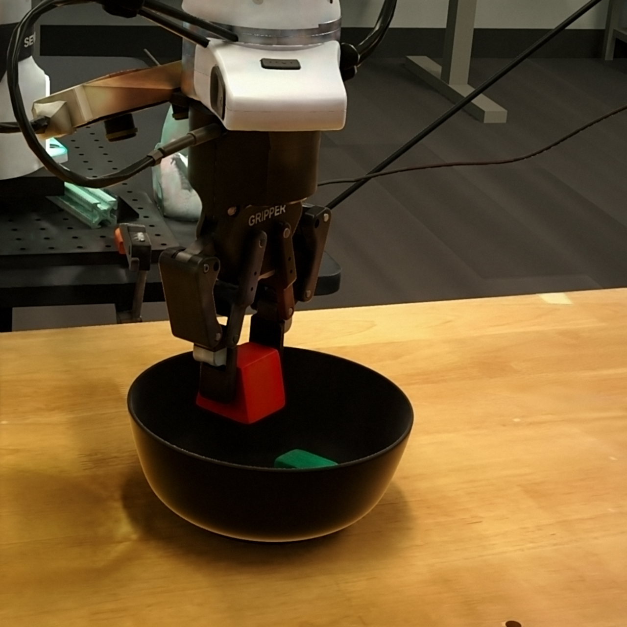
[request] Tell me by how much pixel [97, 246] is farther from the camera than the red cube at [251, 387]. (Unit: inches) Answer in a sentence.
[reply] The depth gap between the red cube at [251, 387] and the farther pixel [97, 246] is 19.2 inches.
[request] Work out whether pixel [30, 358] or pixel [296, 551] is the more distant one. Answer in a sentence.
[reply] Between pixel [296, 551] and pixel [30, 358], the one that lies farther from the camera is pixel [30, 358].
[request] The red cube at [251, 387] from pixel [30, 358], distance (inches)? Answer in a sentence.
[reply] The red cube at [251, 387] and pixel [30, 358] sit about 10.3 inches from each other.
